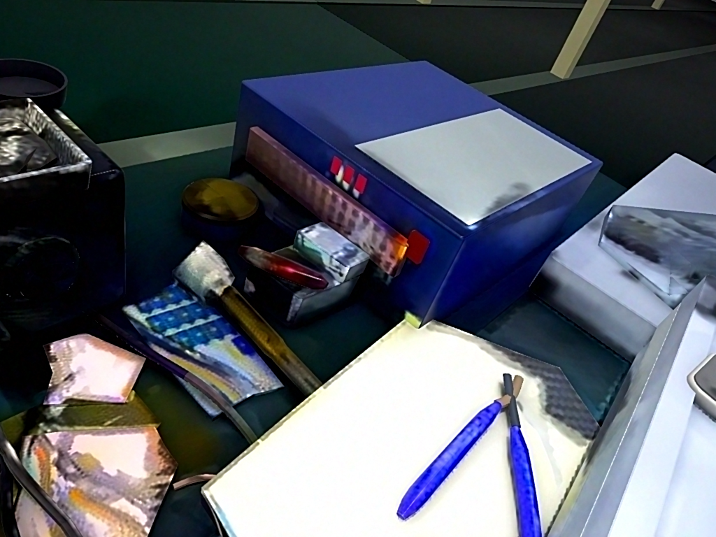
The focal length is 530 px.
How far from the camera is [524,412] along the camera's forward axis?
352 millimetres

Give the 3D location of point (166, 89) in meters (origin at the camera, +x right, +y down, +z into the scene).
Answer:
(-0.212, -0.197, 0.582)

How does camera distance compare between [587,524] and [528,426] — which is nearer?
[587,524]

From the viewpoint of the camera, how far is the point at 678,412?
0.835 ft

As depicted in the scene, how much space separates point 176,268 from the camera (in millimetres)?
361

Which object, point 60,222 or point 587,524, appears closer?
point 587,524

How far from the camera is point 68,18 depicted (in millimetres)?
649

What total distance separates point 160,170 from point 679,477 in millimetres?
429

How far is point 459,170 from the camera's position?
0.394 metres

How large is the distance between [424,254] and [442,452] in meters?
0.126

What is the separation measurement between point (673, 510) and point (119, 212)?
12.02 inches

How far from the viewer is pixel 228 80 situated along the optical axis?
644 millimetres

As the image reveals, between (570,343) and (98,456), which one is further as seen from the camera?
(570,343)

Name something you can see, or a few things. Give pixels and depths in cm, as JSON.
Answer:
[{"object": "tray", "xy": [591, 491], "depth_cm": 25.1}, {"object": "blue-handled pliers", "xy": [485, 417], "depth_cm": 32.1}, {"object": "blue box", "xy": [307, 173], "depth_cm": 38.9}]

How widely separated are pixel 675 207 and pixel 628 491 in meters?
0.490

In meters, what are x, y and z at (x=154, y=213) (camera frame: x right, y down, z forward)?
(-0.161, -0.043, 0.418)

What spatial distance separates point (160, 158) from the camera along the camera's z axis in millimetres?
475

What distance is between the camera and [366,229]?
0.370 m
